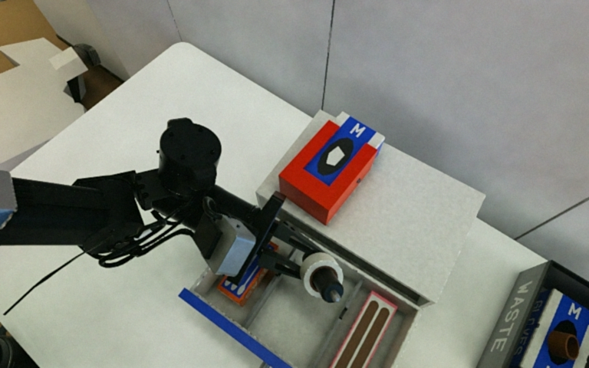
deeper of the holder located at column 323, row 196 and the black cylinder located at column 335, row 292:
The holder.
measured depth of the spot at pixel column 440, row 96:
47.7 cm.
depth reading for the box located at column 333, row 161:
44.0 cm.
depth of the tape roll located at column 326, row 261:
37.8 cm.
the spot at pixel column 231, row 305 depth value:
47.0 cm.
